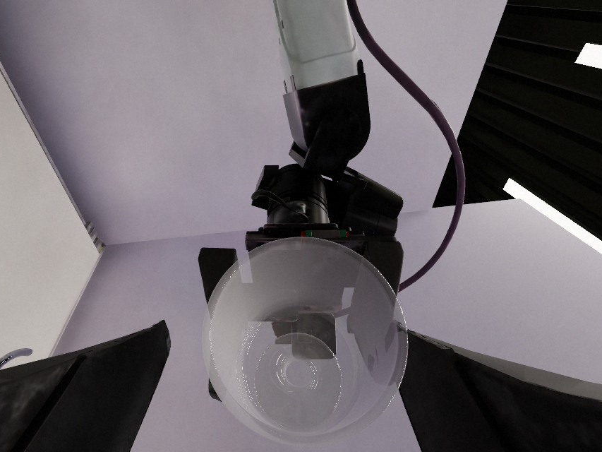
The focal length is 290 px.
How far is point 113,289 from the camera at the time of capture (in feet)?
2.074

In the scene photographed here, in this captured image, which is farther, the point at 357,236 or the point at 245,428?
the point at 245,428

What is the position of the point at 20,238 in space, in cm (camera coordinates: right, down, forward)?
(-45.7, 2.0, 45.1)

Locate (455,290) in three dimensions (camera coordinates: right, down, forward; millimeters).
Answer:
(344, 144, 660)

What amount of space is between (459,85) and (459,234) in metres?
0.381

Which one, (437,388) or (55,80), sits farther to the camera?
(55,80)

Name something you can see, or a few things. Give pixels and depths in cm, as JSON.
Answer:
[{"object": "clear wine glass", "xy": [311, 340], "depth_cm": 16.5}]

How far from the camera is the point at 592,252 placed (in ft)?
2.540

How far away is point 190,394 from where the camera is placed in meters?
0.468

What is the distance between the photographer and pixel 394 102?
0.682m

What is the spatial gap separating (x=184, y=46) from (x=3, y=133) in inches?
12.97

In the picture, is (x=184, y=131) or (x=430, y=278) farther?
(x=430, y=278)

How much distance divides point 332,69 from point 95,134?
58.6cm

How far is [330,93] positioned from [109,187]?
63.9cm

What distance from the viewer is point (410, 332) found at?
0.096 meters

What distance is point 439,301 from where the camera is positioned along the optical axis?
634mm

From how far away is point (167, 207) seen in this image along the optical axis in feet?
2.358

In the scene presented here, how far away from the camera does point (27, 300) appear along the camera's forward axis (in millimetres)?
455
